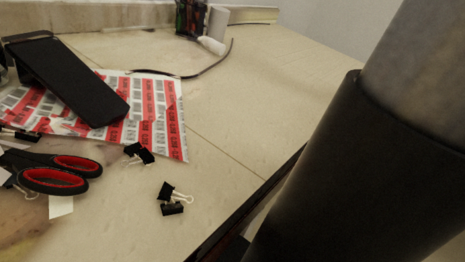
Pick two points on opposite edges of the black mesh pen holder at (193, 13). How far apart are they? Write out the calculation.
True span ~ 8.5 cm
Opposite edges: (178, 16), (205, 21)
Span in the image = sqrt((205 - 178)**2 + (21 - 16)**2) = 27 px
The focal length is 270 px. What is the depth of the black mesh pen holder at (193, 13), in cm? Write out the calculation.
Distance from the camera = focal length * true span / span in the image = 270 * 8.5 / 27 = 85.0 cm
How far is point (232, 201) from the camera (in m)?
0.37
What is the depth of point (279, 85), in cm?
75.6
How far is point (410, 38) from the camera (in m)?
0.18
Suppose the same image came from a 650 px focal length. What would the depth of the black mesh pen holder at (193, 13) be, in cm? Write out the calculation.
Distance from the camera = focal length * true span / span in the image = 650 * 8.5 / 27 = 204.6 cm
